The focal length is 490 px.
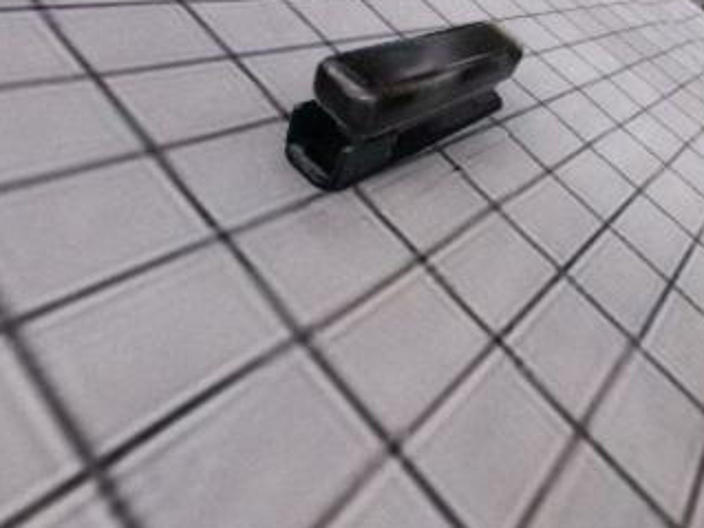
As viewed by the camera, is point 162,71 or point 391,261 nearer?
point 391,261

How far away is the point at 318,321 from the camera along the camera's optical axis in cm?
15.0

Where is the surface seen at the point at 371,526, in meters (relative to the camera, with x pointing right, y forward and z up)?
(0.008, 0.124, -0.058)

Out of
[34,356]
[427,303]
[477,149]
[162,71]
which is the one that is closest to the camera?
[34,356]

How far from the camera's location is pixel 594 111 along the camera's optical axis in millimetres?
267

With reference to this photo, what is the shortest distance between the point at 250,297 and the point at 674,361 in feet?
0.50

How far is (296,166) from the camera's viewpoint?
0.18 metres

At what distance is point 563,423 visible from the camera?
0.482 ft

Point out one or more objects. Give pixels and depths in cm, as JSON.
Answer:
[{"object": "black stapler", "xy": [416, 96], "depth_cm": 16.1}]

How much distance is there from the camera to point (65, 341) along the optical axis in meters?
0.14

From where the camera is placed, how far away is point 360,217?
0.17 m

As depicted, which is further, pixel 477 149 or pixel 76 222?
pixel 477 149

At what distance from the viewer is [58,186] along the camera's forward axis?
15.8 cm

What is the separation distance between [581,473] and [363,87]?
132 millimetres

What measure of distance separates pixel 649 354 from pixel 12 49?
240mm

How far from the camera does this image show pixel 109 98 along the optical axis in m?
0.18

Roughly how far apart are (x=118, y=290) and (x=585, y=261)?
0.16 m

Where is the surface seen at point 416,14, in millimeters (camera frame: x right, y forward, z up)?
(39, 274, 149)
